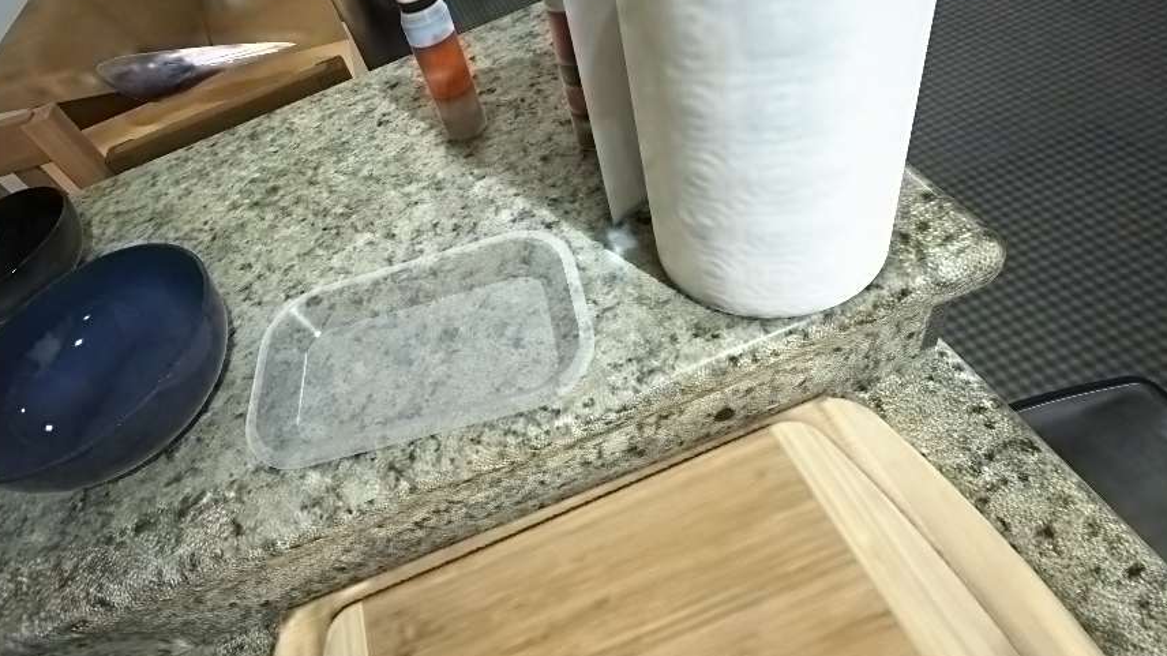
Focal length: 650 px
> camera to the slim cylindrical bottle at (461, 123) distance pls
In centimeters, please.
56cm
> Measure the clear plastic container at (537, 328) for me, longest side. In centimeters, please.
22cm
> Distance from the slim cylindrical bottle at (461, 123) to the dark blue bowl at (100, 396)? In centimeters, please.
35cm
